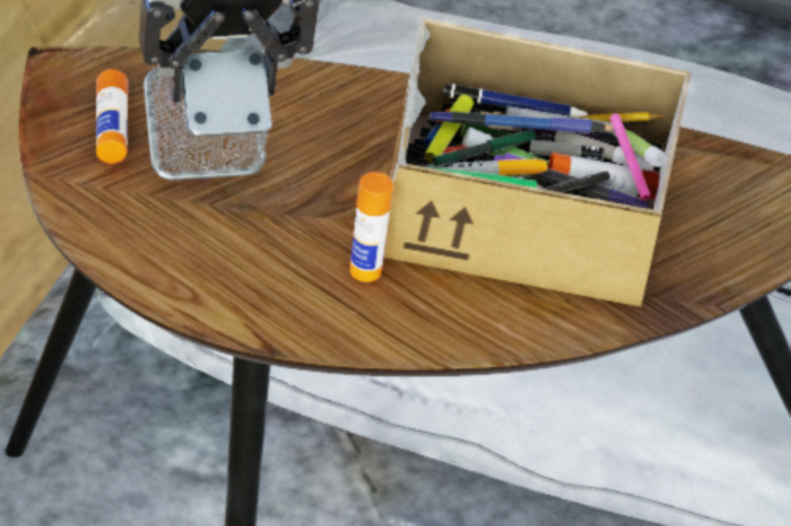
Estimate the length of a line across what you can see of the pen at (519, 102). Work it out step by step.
Real size ≈ 12.6 cm
Opposite edges: (444, 89), (587, 114)
Size in the image = √((587 − 444)² + (114 − 89)²) = 145 px
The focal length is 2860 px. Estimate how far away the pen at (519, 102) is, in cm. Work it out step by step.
Depth = focal length × real size / size in the image = 2860 × 12.6 / 145 = 248.5 cm
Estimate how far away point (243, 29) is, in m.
2.305
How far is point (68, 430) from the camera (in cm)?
292.2
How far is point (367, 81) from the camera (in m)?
2.564
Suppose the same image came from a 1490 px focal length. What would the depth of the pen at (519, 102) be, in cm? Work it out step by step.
Depth = focal length × real size / size in the image = 1490 × 12.6 / 145 = 129.5 cm
